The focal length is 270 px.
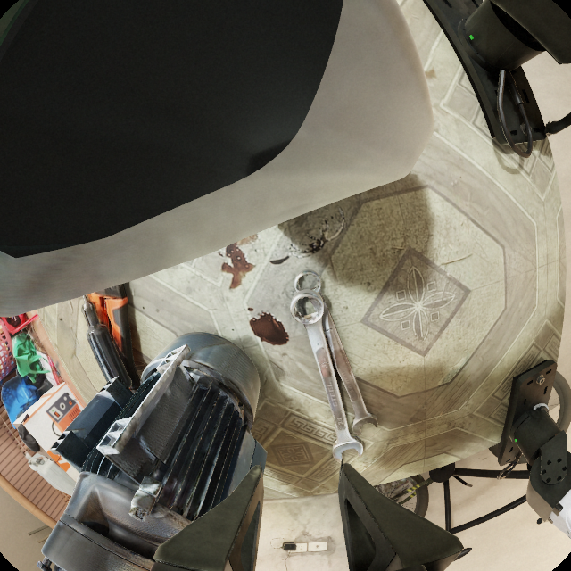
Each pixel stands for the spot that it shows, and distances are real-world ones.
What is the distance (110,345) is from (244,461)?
189 millimetres

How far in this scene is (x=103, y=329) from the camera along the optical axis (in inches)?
9.80

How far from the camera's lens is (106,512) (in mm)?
91

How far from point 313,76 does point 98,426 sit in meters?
0.28

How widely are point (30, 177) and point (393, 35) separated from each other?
0.07m

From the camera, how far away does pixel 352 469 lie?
3.87 inches

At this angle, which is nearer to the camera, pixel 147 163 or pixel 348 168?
pixel 348 168

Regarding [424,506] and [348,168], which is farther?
[424,506]

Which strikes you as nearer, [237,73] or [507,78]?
[237,73]

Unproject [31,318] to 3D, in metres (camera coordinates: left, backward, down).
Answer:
(1.181, -0.852, 0.152)

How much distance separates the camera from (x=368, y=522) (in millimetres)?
62

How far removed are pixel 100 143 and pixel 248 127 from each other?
99 millimetres

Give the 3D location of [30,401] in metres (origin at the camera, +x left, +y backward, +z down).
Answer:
(1.281, -0.827, 0.585)

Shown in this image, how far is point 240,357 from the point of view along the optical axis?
0.25 meters

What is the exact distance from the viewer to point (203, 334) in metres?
0.26

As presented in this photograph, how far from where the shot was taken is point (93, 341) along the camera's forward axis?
238mm

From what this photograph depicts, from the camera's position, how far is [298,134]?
0.050ft
